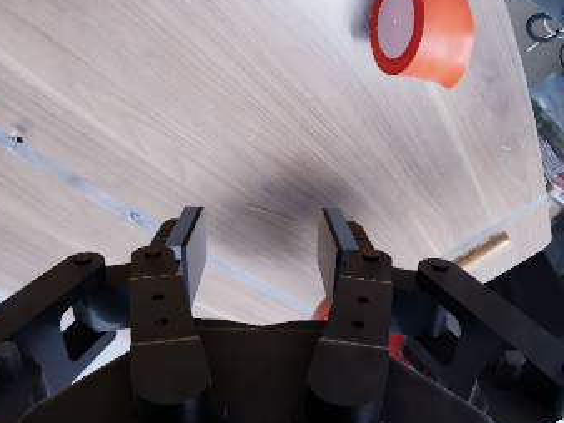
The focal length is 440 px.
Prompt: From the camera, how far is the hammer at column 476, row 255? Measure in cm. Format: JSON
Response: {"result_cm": 72}

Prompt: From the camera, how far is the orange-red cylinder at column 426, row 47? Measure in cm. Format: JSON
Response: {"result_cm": 30}

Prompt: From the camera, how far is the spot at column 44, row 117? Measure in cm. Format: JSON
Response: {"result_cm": 37}

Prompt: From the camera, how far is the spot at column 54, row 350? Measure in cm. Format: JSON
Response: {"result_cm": 9}

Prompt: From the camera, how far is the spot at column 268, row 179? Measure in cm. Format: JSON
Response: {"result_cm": 50}

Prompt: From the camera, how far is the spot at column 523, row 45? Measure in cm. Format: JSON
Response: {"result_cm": 147}

